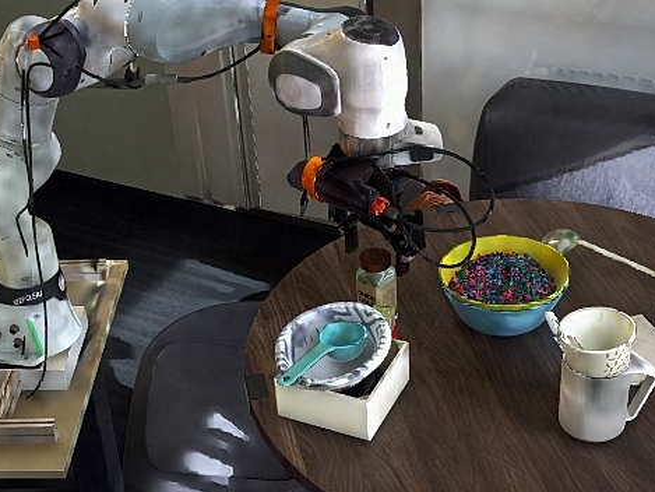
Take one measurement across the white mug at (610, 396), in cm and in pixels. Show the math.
Actual size ≈ 10.6 cm
Opposite edges: (560, 396), (648, 396)
Apparent size = 648 - 560 = 88 px
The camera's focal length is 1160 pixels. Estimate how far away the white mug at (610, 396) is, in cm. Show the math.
Depth = focal length * actual size / apparent size = 1160 * 10.6 / 88 = 139.7 cm
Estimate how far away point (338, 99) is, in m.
1.428
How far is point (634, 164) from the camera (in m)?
2.705
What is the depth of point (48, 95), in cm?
164.1
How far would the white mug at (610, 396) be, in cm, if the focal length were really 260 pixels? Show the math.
Depth = focal length * actual size / apparent size = 260 * 10.6 / 88 = 31.3 cm
